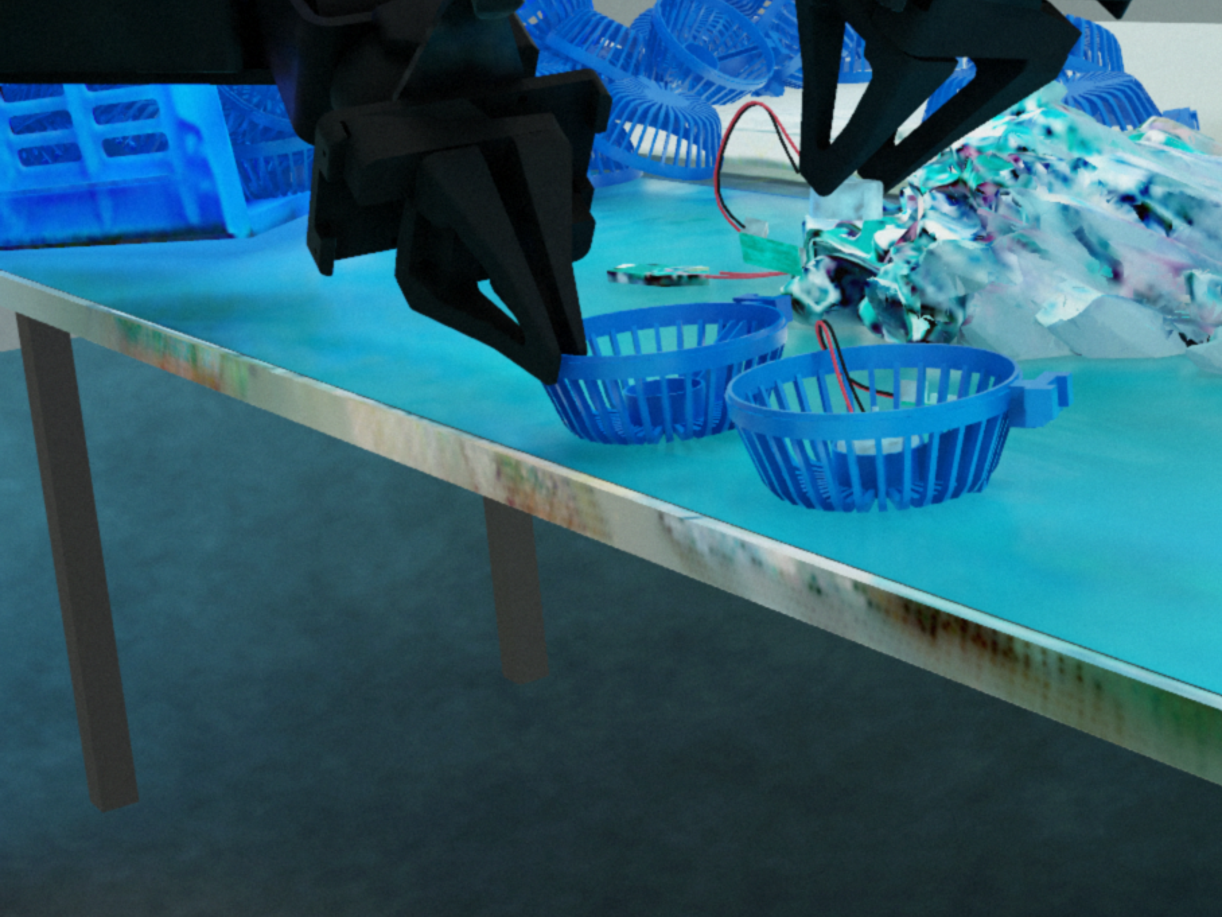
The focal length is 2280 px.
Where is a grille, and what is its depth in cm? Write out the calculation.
Location: (673, 65)
Edge pixels: (651, 16), (765, 83)
Span in pixels = sqrt((765 - 651)^2 + (83 - 16)^2) = 132 px
Real span ≈ 8.2 cm
Distance = focal length * real span / span in pixels = 2280 * 8.2 / 132 = 141.6 cm
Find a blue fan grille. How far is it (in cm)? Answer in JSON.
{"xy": [666, 414], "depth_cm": 72.5}
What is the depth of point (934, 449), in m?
0.631
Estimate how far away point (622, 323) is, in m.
0.798
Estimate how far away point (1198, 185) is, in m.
0.877
